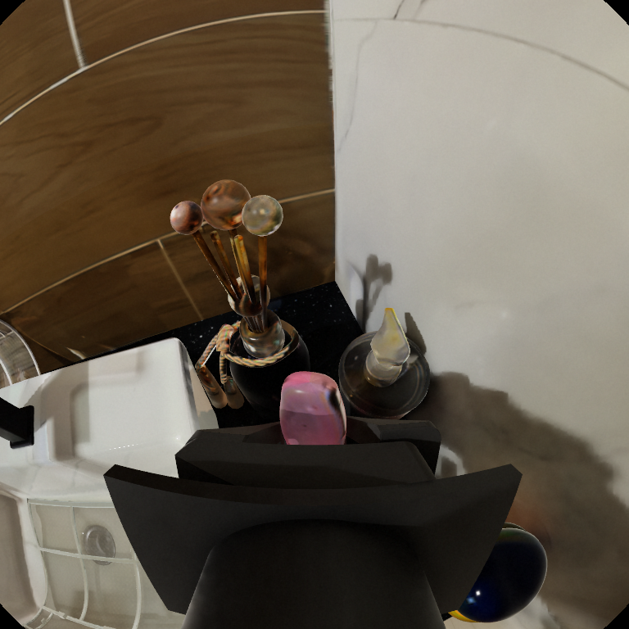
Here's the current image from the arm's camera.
| sensor-to-reed diffuser bottle @ (228,205) distance | 120 millimeters |
| sensor-to-black tap @ (22,434) distance | 169 millimeters |
| sensor-to-point at (339,421) distance | 121 millimeters |
| sensor-to-point at (347,382) distance | 232 millimeters |
| sensor-to-point at (209,6) distance | 129 millimeters |
| sensor-to-point at (351,296) distance | 401 millimeters |
| the point at (67,495) camera range | 219 millimeters |
